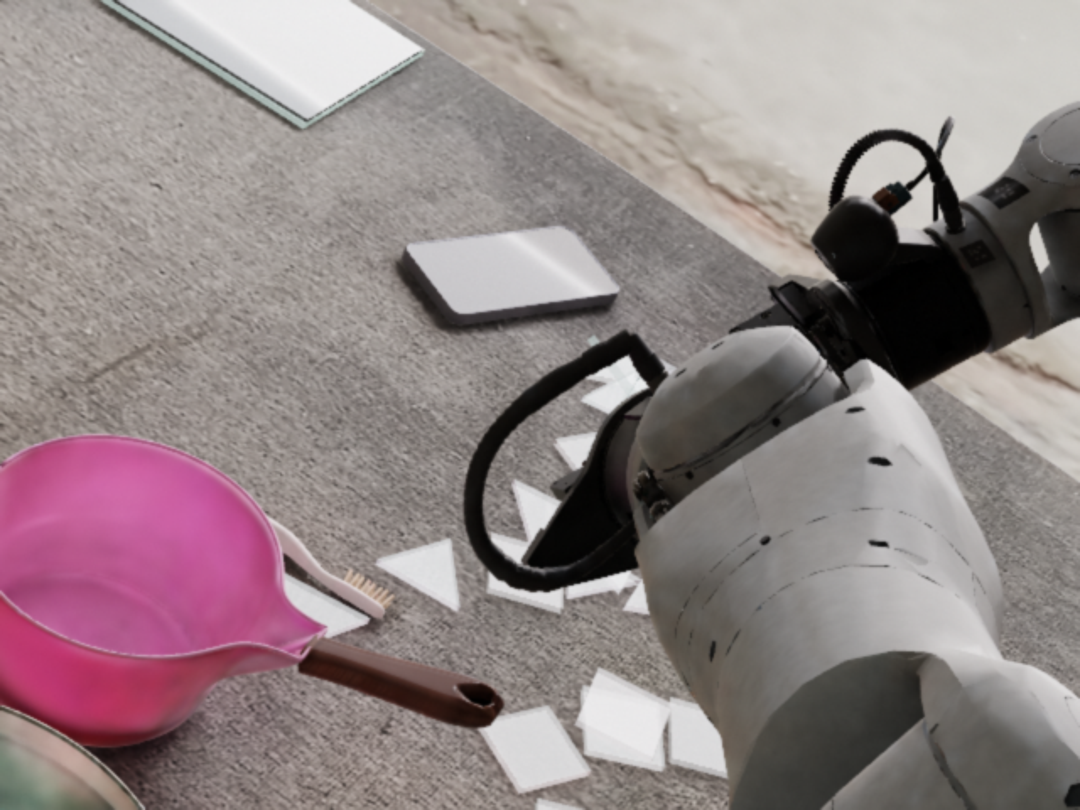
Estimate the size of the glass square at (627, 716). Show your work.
Actual span ≈ 5.0 cm
Edges: (585, 695), (662, 733)
Span in the image = √((662 - 585)² + (733 - 695)²) = 86 px
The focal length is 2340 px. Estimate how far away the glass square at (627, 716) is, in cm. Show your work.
Distance = focal length × actual span / span in the image = 2340 × 5.0 / 86 = 136.0 cm
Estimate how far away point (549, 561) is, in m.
0.987
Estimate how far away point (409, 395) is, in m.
1.547
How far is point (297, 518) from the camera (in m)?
1.421
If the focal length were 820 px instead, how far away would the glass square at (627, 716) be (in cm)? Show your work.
Distance = focal length × actual span / span in the image = 820 × 5.0 / 86 = 47.7 cm
